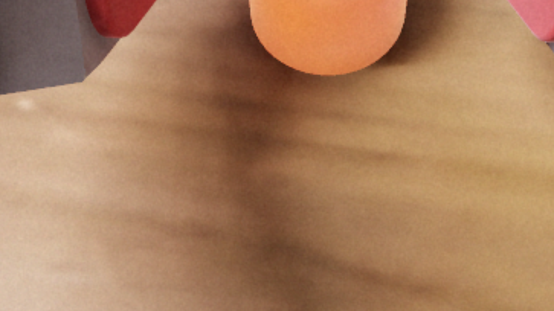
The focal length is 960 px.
Is the spot at <176, 52> more distant from the camera than 390 mm?
no
Which of these is closer to the viewer: the spot at <299, 6> or the spot at <202, 16>?
the spot at <299, 6>
Estimate the distance between the camera and the spot at <170, 150>.
approx. 160 mm
The spot at <109, 200> — depth?
approx. 157 mm
